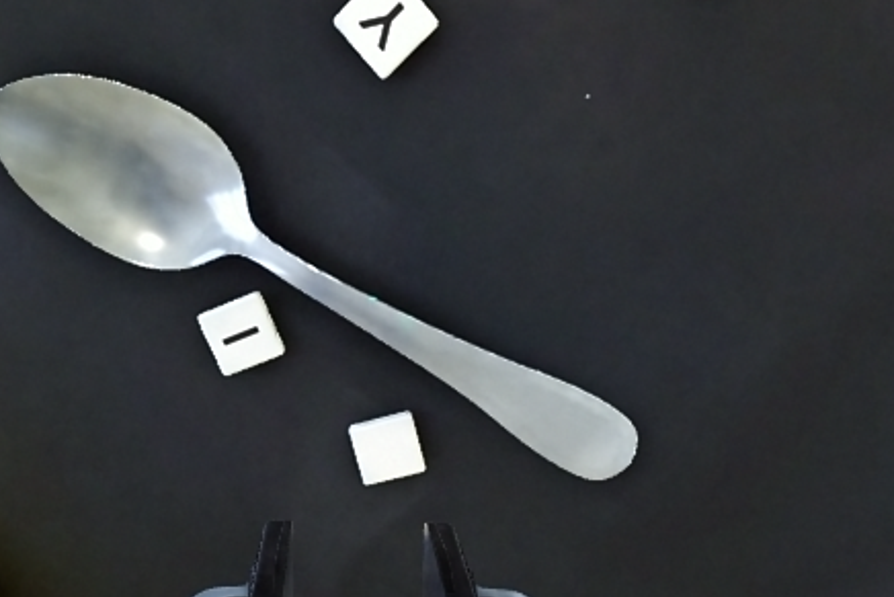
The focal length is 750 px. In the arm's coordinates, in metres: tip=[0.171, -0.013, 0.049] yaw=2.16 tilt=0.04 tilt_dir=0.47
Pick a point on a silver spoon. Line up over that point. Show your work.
Silver spoon: at (144, 167)
Where the gripper would land: (355, 468)
Error right in the image ~ -0.056 m
Error up in the image ~ 0.088 m
Image right, in the arm's axes = (cos(yaw), sin(yaw)) = (cos(2.16), sin(2.16)) = (-0.556, 0.831)
Image up, in the arm's axes = (-sin(yaw), cos(yaw)) = (-0.831, -0.556)
Move = error right * image right + error up * image up = -0.056 * (-0.556, 0.831) + 0.088 * (-0.831, -0.556) = (-0.042, -0.095) m
Target = tip + move = (0.171, -0.013) + (-0.042, -0.095) = (0.129, -0.108) m
Distance to move = sqrt((-0.042)**2 + (-0.095)**2) = 0.104 m
Lined up before moving (within 0.02 m)? 0.104 >= 0.02, so no
